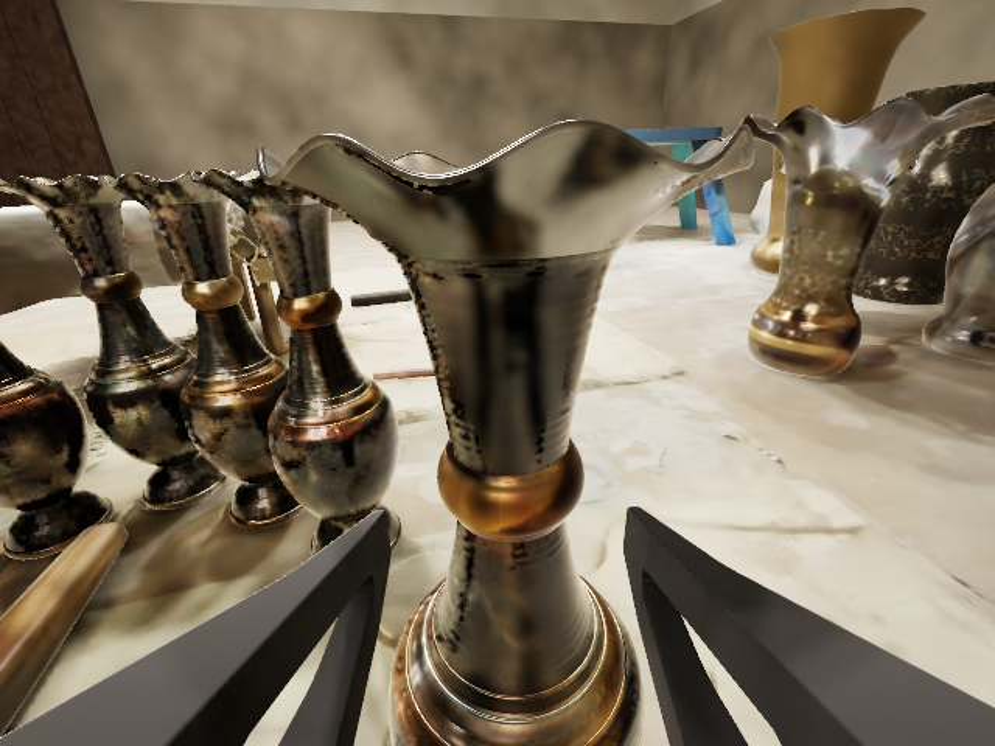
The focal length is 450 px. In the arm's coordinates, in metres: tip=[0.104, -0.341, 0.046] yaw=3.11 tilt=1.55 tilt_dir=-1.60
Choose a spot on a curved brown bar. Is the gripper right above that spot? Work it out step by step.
Curved brown bar: pixel (34, 633)
Spot straight below the gripper: (510, 667)
Gap right in the image ≈ -0.314 m
Gap up in the image ≈ 0.114 m
Image right, in the arm's axes = (cos(yaw), sin(yaw)) = (cos(3.11), sin(3.11)) = (-1.000, 0.032)
Image up, in the arm's axes = (-sin(yaw), cos(yaw)) = (-0.032, -1.000)
Move = gap right × image right + gap up × image up = -0.314 × (-1.000, 0.032) + 0.114 × (-0.032, -1.000) = (0.310, -0.124) m
Goal = tip + move = (0.104, -0.341) + (0.310, -0.124) = (0.414, -0.465) m
Length of the move = √(0.310² + (-0.124)²) = 0.334 m
Lined up (within 0.02 m)? 0.334 ≥ 0.02, so no
